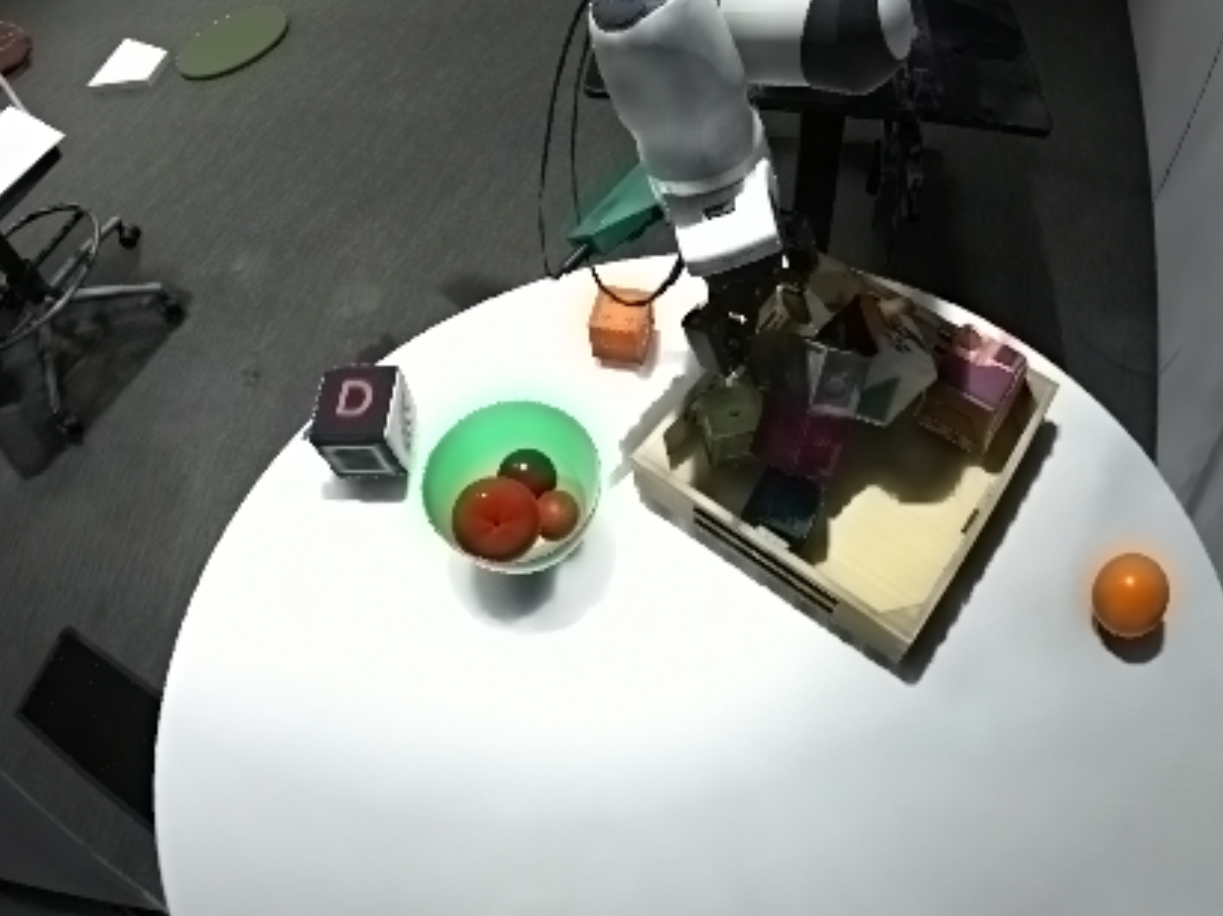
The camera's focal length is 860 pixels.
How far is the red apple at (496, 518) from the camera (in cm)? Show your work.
True span: about 7.1 cm
Opposite edges: (453, 518), (541, 518)
Apparent span = 541 - 453 = 88 px
Distance = focal length * true span / apparent span = 860 * 7.1 / 88 = 69.4 cm
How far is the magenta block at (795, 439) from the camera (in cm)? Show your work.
True span: about 7.6 cm
Opposite edges: (756, 427), (841, 454)
Apparent span = sqrt((841 - 756)^2 + (454 - 427)^2) = 89 px
Distance = focal length * true span / apparent span = 860 * 7.6 / 89 = 73.4 cm
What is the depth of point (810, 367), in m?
0.661
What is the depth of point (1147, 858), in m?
0.523
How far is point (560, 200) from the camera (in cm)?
206.3
